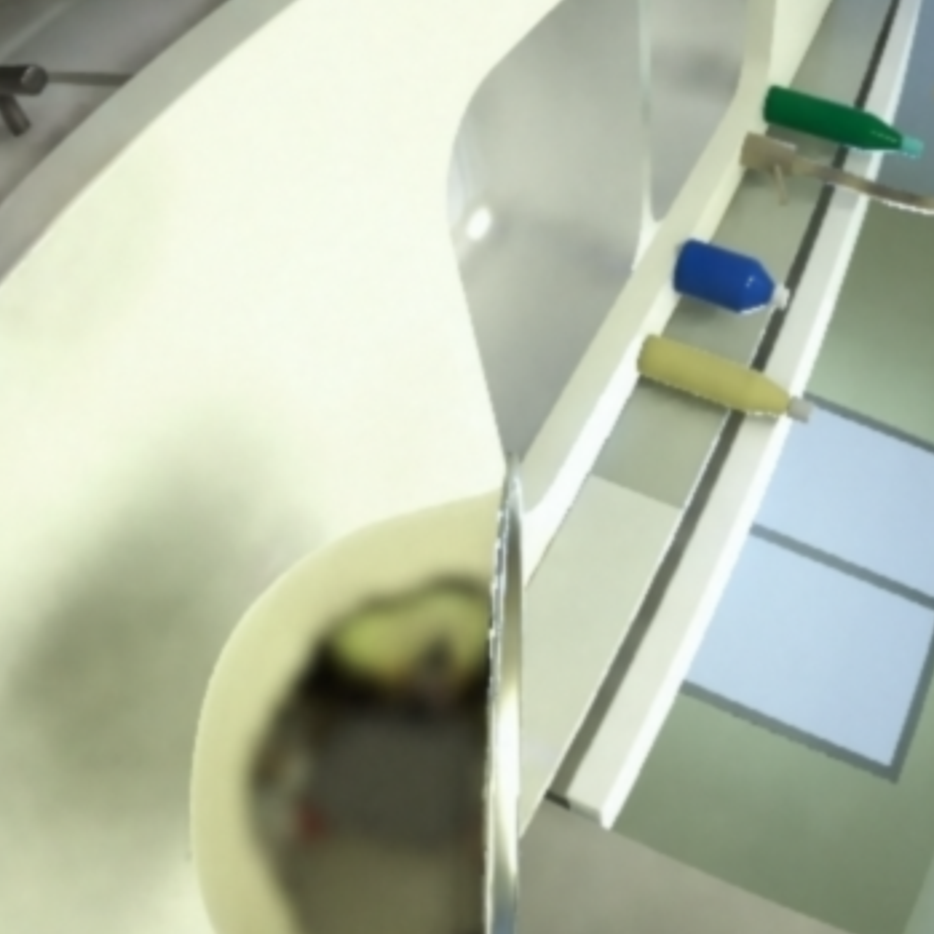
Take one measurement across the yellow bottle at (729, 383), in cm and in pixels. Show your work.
Real span ≈ 19.7 cm
Edge pixels: (640, 351), (810, 412)
Span in pixels = √((810 - 640)² + (412 - 351)²) = 181 px
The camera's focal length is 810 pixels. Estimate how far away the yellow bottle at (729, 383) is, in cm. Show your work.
Depth = focal length × real span / span in pixels = 810 × 19.7 / 181 = 88.2 cm
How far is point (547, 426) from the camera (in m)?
0.80
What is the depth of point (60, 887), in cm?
30.6
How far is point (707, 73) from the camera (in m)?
1.02
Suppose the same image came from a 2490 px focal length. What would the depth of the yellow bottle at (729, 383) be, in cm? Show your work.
Depth = focal length × real span / span in pixels = 2490 × 19.7 / 181 = 271.0 cm
